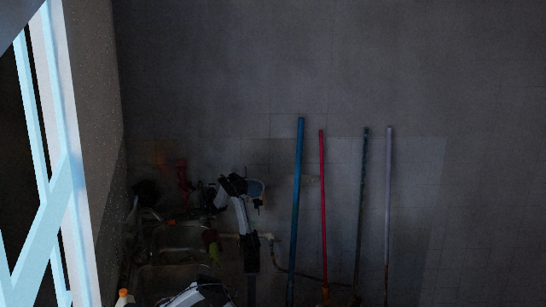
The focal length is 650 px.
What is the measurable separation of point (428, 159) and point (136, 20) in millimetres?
1694

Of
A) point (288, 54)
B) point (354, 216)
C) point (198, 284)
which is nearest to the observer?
point (198, 284)

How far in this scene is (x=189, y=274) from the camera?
125.79 inches

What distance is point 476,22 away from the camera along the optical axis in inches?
125.32

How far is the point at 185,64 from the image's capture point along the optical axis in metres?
3.186

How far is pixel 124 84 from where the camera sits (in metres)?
3.216

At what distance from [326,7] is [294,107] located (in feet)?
1.770

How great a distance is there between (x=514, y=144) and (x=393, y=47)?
0.913 m

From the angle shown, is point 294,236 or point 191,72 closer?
point 191,72

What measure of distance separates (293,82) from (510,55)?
1104 mm

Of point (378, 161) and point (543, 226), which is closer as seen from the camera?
point (378, 161)

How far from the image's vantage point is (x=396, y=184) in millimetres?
3601

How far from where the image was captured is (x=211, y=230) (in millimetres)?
3410

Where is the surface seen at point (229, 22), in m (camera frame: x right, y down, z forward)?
(-0.209, -0.624, 3.101)

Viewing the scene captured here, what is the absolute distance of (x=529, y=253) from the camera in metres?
3.897

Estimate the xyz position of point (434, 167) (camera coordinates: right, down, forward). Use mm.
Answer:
(885, 77, 3564)

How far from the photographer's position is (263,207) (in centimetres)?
361.5

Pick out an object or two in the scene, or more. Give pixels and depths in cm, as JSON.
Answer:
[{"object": "red broom handle", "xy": [326, 289], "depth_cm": 367.7}, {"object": "long thin rod", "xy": [387, 199], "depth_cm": 354.6}, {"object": "maroon cloth", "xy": [206, 239], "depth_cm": 334.9}, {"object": "long red utensil", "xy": [182, 163], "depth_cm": 343.3}, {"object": "blue mop handle", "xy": [298, 167], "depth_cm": 341.6}]
